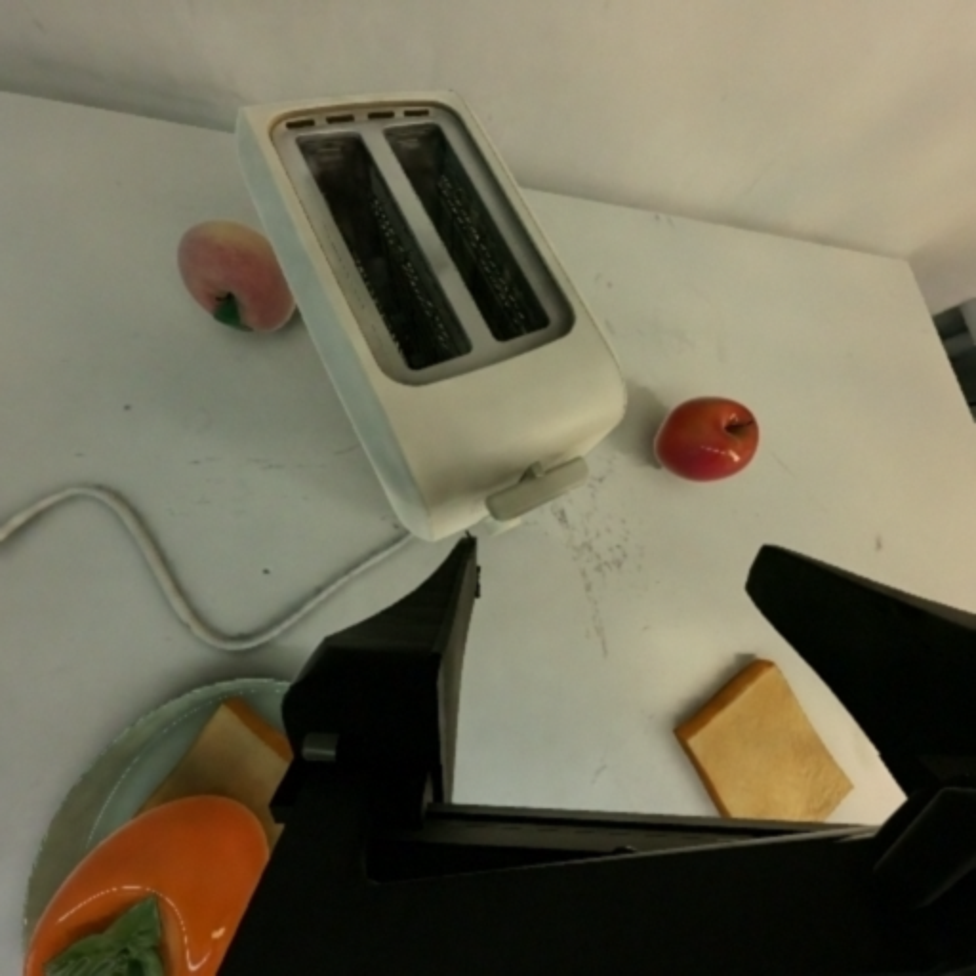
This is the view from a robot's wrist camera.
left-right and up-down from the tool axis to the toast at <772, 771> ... right: 186 mm, then down: 244 mm
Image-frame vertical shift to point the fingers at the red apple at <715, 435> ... up
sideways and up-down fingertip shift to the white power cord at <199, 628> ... left: 256 mm, then down: 107 mm
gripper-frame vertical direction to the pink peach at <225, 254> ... up
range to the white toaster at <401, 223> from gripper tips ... 191 mm
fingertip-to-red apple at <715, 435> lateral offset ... right: 136 mm
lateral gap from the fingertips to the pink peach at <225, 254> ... left: 240 mm
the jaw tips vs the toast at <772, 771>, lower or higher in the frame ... higher
